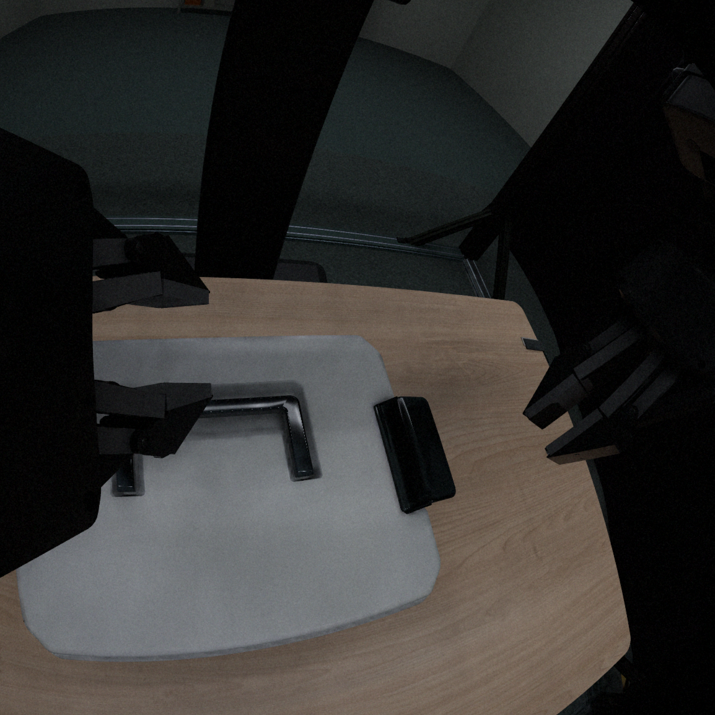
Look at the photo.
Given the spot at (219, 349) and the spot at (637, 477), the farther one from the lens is the spot at (637, 477).
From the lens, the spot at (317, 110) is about 0.409 m away.
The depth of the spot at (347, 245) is 1.462 m.
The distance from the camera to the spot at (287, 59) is 0.338 m.
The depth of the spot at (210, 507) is 0.170 m.
